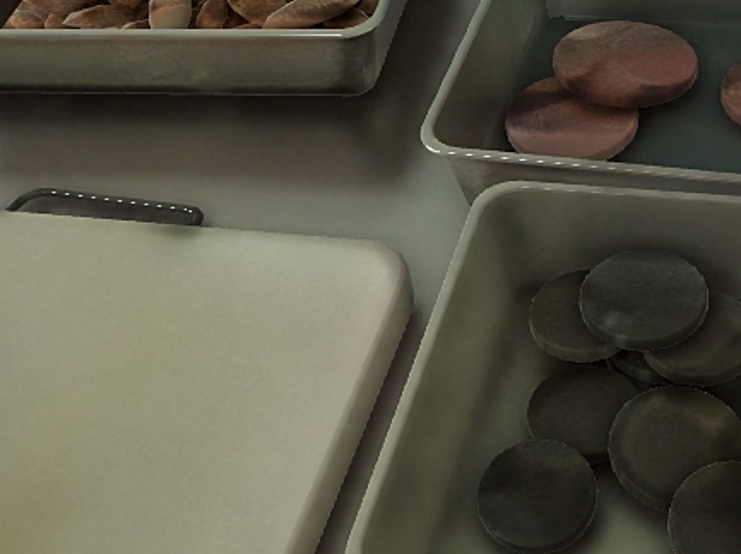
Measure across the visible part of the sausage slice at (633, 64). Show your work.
Real size ≈ 7.0 cm
Edge pixels: (553, 64), (697, 64)
Apparent size = 697 - 553 = 144 px
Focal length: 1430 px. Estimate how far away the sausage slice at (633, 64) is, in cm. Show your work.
Distance = focal length * real size / apparent size = 1430 * 7.0 / 144 = 69.5 cm
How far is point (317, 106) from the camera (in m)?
0.725
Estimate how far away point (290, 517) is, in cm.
52.0
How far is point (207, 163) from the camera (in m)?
0.703
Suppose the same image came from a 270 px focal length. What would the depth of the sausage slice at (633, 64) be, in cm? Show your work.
Distance = focal length * real size / apparent size = 270 * 7.0 / 144 = 13.1 cm
